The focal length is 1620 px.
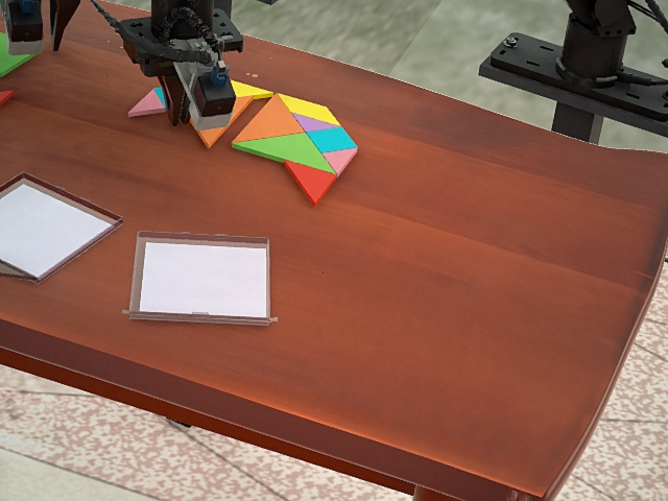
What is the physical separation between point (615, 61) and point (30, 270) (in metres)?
0.647

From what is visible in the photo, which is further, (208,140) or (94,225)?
(208,140)

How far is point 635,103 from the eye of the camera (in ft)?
5.347

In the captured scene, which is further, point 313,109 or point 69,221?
point 313,109

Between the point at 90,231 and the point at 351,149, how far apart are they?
0.278 meters

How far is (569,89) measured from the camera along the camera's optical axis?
165.6 cm

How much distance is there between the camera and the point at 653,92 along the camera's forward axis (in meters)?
1.653

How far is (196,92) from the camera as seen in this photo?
4.714 ft

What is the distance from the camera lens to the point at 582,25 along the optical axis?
1.631 metres

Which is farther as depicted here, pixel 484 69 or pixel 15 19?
pixel 484 69

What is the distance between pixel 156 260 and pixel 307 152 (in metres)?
0.223

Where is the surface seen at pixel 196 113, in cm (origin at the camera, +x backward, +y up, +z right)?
(-144.1, 12.2, -12.2)

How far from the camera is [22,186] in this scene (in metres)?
1.447

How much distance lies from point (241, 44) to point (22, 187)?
24.1 centimetres

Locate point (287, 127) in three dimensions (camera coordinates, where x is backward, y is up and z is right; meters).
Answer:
(-1.562, 0.118, -0.045)

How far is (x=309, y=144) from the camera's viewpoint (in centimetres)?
154.1

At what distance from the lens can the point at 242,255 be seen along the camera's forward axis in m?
1.391
